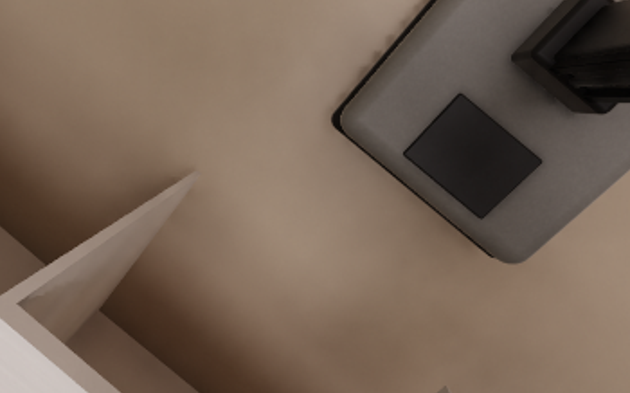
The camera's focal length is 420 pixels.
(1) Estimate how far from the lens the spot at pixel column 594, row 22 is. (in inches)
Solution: 28.1 in
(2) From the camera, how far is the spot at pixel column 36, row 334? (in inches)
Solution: 14.1 in
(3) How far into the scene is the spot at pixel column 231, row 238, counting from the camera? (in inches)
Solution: 43.3 in
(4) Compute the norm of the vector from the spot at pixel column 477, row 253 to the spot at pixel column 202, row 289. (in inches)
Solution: 27.7 in
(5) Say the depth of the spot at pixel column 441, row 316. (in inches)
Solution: 45.5 in
